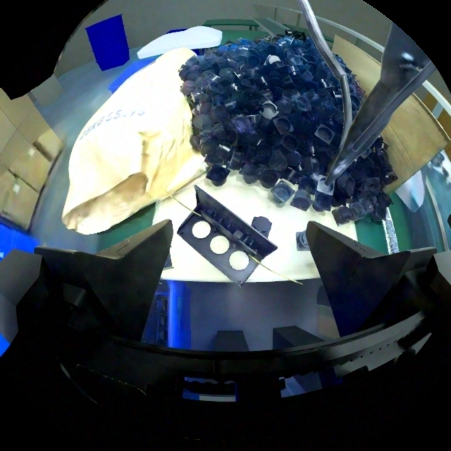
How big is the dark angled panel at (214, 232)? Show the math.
Physical span ≈ 18.0 cm
Edges: (190, 213), (257, 266)
Span in the image = sqrt((257 - 190)^2 + (266 - 213)^2) = 85 px
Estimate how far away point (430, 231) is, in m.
0.412
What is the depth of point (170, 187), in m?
0.378
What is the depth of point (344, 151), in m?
0.132
